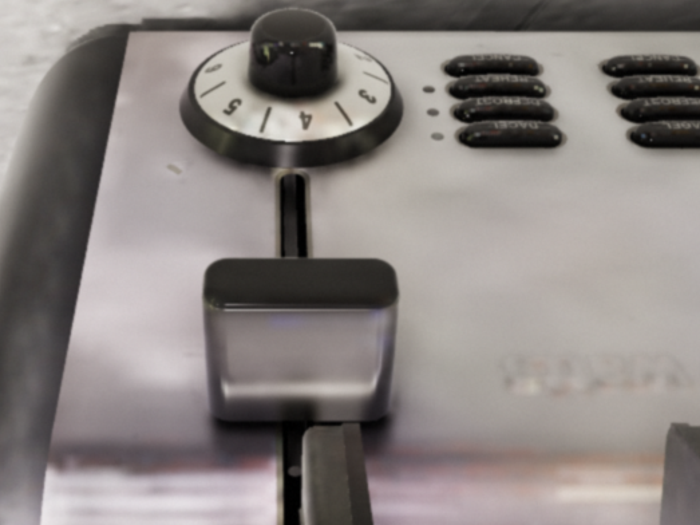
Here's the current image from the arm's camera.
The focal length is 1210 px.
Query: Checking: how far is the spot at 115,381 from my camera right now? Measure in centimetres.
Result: 21.4 centimetres
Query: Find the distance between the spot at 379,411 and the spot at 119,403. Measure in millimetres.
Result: 45 millimetres
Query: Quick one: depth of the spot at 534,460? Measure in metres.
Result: 0.205 metres
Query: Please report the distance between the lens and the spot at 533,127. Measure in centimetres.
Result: 27.5 centimetres
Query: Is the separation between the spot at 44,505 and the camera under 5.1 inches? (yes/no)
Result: No
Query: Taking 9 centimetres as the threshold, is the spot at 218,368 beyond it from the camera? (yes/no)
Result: Yes
